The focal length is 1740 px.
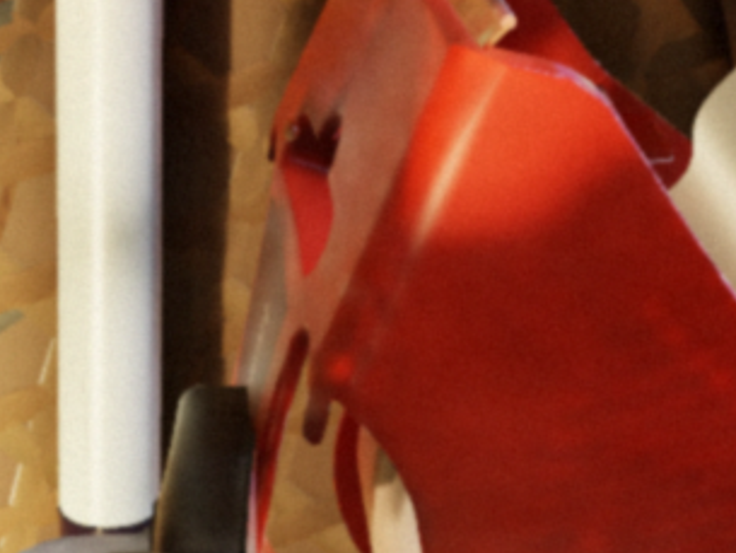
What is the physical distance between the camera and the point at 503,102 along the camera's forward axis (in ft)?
0.400

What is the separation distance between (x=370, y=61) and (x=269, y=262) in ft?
0.083

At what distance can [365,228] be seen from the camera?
13.0 centimetres

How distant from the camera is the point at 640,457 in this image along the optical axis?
135mm

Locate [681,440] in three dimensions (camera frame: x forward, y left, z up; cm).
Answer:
(13.4, -2.4, -1.3)

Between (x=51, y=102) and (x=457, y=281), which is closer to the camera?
(x=457, y=281)

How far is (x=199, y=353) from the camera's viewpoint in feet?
0.663

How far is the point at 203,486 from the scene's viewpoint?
0.464ft

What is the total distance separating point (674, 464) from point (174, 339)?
0.264 ft

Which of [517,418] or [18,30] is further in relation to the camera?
[18,30]

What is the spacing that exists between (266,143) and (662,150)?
46 mm

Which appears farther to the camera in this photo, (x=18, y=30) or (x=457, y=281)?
(x=18, y=30)

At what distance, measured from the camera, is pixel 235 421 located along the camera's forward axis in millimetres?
153

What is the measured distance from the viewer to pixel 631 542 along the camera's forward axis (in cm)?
13.8

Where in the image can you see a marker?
(102, 78)

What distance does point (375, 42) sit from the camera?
147mm

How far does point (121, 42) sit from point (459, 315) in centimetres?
5.8

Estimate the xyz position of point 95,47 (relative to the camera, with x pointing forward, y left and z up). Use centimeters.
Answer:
(16.9, 2.7, 2.2)

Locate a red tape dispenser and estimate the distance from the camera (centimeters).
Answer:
[691, 435], 13.4 centimeters
